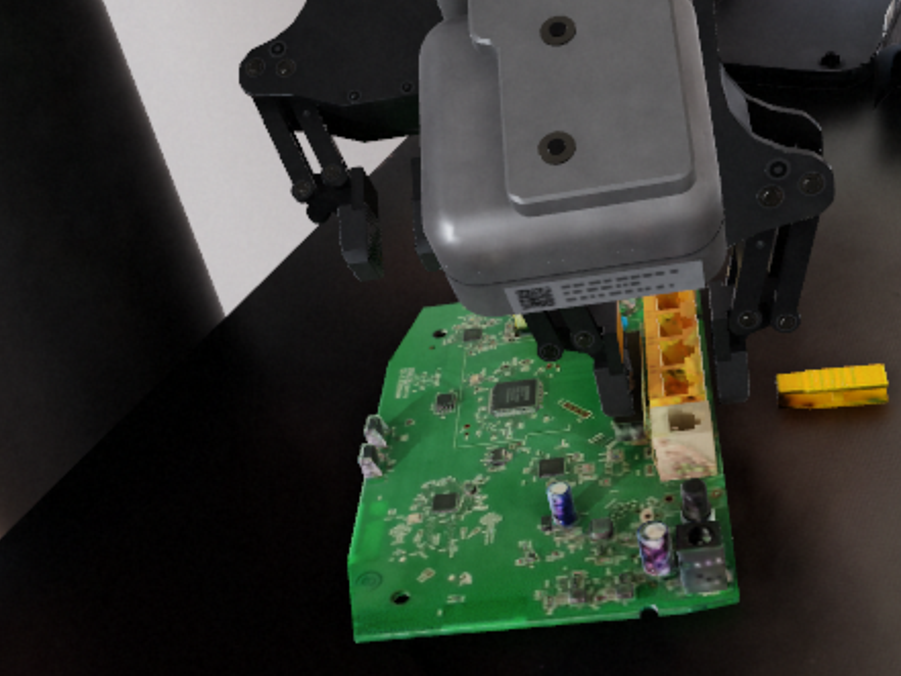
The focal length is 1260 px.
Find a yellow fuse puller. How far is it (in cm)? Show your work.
Pixel: (789, 391)
Endpoints: (776, 391), (886, 383)
Apparent size = √((886 − 776)² + (391 − 383)²) = 110 px
Real size ≈ 3.1 cm
Depth = focal length × real size ÷ apparent size = 1260 × 3.1 ÷ 110 = 35.5 cm
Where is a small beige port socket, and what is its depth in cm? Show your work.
Pixel: (695, 458)
Endpoints: (651, 445), (712, 437)
Apparent size = √((712 − 651)² + (445 − 437)²) = 62 px
Real size ≈ 1.6 cm
Depth = focal length × real size ÷ apparent size = 1260 × 1.6 ÷ 62 = 32.5 cm
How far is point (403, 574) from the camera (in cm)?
33.8
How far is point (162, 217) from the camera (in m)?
0.491
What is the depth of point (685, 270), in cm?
17.9
